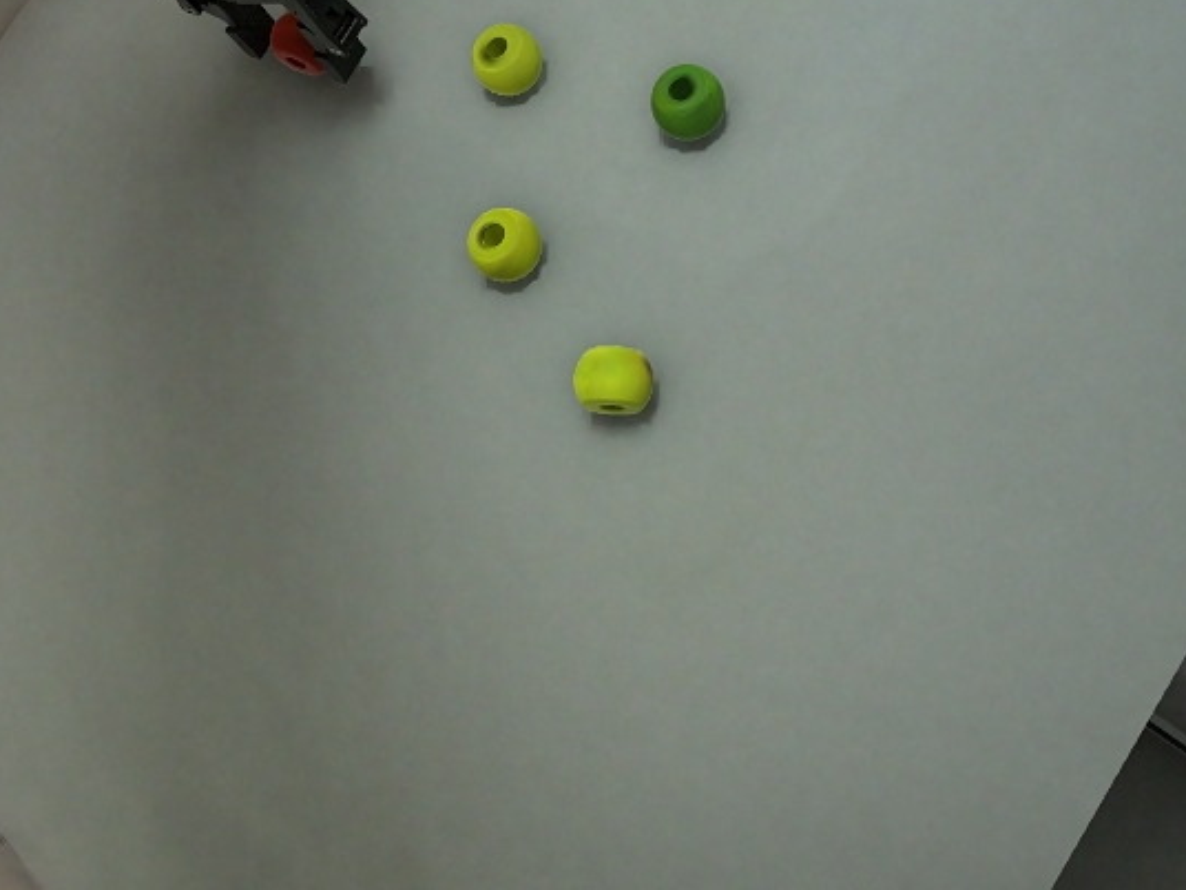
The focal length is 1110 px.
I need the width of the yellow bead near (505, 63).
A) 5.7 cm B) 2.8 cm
B

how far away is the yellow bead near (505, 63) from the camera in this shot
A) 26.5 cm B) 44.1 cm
B

